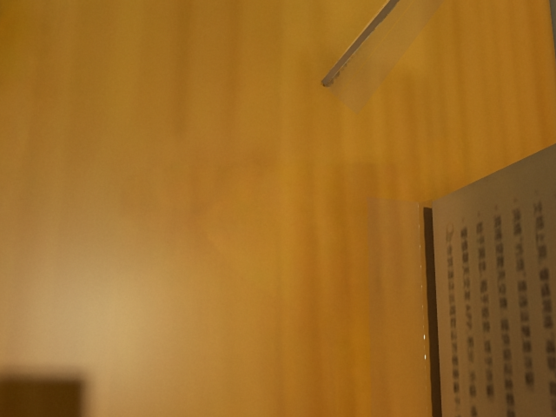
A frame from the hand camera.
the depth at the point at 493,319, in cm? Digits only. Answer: 19.3
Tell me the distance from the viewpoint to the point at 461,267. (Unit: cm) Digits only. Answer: 21.2
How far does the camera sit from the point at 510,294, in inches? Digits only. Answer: 7.3
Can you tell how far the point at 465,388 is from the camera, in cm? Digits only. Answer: 20.3
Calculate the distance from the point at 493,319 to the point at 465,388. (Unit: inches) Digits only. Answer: 1.1
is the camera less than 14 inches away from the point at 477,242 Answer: yep
